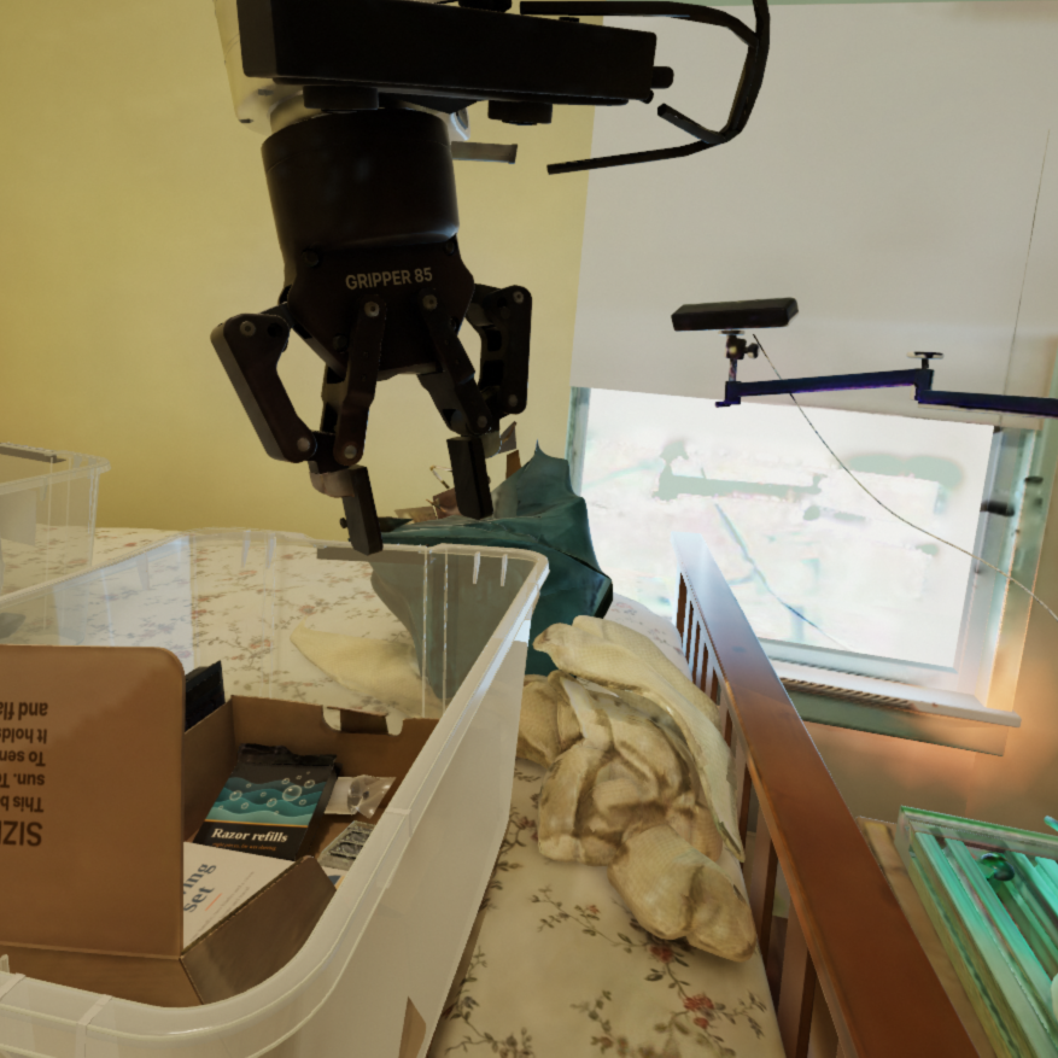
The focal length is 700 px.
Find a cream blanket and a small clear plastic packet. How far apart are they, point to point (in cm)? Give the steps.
Cream blanket: at (605, 782), depth ≈ 66.7 cm
Small clear plastic packet: at (355, 794), depth ≈ 66.8 cm
Gap across the image ≈ 24.0 cm
Depth gap = 66.8 - 66.7 = 0.1 cm
Distance = sqrt(gap across the image^2 + depth gap^2) = sqrt(24.0^2 + 0.1^2) = 24.0 cm
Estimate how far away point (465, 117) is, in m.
0.34
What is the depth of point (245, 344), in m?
0.25
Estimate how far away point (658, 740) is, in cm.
66.3
